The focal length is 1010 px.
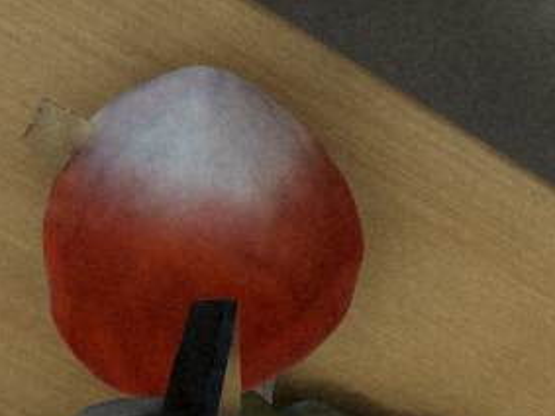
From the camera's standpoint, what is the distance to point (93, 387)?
30.7cm

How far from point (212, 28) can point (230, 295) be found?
8.7cm

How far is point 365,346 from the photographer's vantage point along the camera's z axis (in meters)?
0.299

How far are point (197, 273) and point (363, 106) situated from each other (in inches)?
3.32

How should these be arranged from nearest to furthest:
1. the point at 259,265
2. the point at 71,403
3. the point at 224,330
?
the point at 224,330
the point at 259,265
the point at 71,403

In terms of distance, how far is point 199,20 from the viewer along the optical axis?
0.270 metres

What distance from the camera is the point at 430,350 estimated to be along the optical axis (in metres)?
0.299

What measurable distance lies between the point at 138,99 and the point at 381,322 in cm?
10.6

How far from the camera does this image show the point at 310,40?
27.2 cm

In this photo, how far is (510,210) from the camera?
0.931 ft

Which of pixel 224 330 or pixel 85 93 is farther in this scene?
pixel 85 93

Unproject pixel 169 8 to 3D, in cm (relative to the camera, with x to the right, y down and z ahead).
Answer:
(-2.8, -5.2, 26.9)

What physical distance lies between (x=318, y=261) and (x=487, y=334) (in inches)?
3.71

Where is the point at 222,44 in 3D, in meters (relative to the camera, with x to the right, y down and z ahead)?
(-0.014, -0.044, 0.272)

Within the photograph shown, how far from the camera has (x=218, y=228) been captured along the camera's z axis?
0.707 feet

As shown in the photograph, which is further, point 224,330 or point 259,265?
point 259,265

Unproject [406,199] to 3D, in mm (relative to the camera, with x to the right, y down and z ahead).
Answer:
(37, -3, 284)

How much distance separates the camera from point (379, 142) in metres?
0.279

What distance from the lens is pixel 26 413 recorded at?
0.310m

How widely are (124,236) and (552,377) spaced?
0.149 meters

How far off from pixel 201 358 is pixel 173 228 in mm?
85

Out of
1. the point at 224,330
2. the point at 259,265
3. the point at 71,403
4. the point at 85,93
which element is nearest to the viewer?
the point at 224,330
